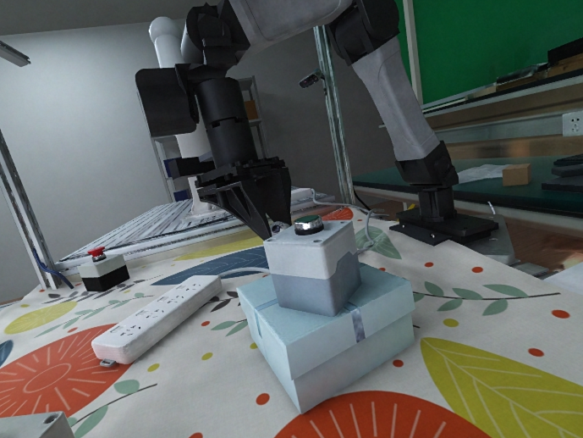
[INFO] greater camera distance (the light blue gift box at 328,375, pixel 183,257): Pixel 183,257.
[INFO] camera range to pixel 172,86: 325 mm.
[INFO] the red button box at 101,280 vs the gift box lid at 286,337 farther: The red button box.
[INFO] distance from camera to the white power strip at 182,299: 478 mm.
[INFO] depth to pixel 371,239: 633 mm.
[INFO] farther object (pixel 207,121 | pixel 256,390): Pixel 207,121.
[INFO] camera-to-pixel 349,372 distance: 275 mm.
